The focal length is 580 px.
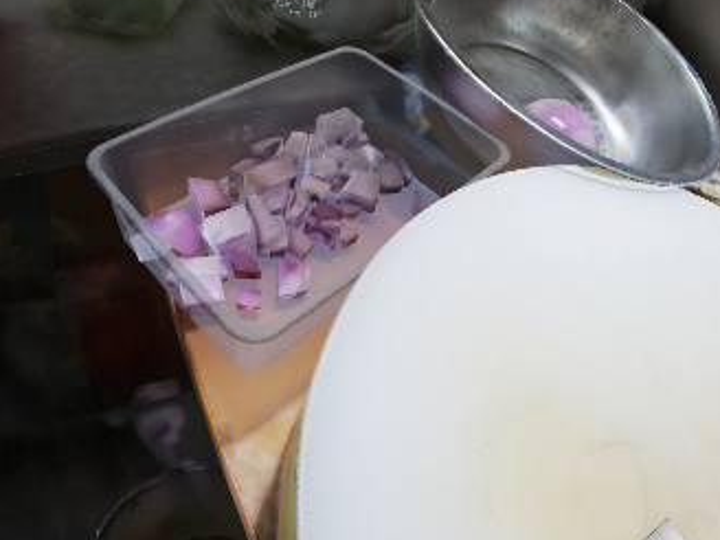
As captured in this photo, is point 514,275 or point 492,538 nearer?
point 492,538

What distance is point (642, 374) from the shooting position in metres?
0.265

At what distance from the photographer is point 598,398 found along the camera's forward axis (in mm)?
252

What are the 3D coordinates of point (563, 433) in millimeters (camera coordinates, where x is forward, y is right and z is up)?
(238, 90, -73)

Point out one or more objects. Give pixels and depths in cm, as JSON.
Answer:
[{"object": "steel mixing bowl", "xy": [525, 45], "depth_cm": 57.5}]

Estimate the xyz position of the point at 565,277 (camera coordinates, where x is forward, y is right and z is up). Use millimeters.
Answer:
(295, 110, -6)

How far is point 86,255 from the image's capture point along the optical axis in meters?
0.742

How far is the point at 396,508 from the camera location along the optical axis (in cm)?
20.6

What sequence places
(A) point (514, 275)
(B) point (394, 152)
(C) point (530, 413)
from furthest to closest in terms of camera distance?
(B) point (394, 152), (A) point (514, 275), (C) point (530, 413)

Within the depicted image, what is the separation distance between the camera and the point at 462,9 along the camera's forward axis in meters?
0.536

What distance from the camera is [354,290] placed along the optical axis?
0.265 meters

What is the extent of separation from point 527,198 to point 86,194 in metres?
0.709

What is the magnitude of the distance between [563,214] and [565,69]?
1.075 ft

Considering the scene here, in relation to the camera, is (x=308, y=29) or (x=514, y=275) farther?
(x=308, y=29)

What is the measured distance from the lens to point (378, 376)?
9.42 inches

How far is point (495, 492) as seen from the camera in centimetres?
21.6

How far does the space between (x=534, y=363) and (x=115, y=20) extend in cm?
47.9

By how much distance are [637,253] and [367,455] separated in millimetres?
208
